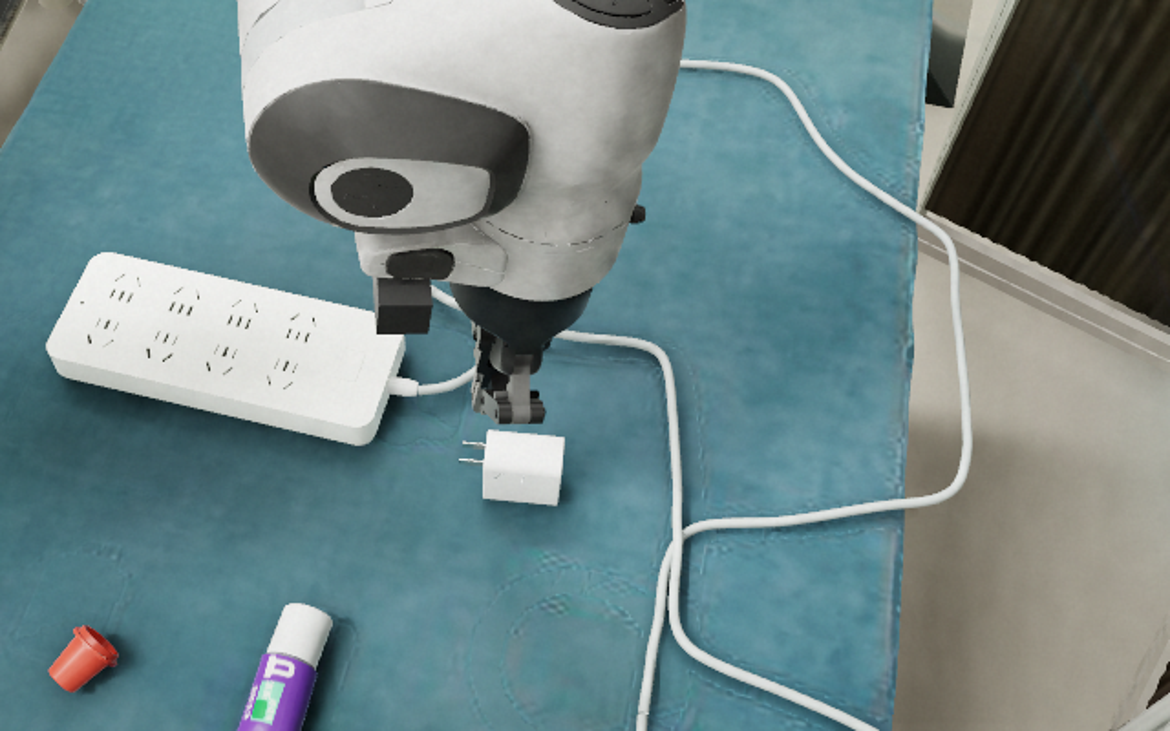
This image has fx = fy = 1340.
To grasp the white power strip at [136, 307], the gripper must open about 9.5 centimetres.
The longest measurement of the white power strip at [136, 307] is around 24.9 centimetres.
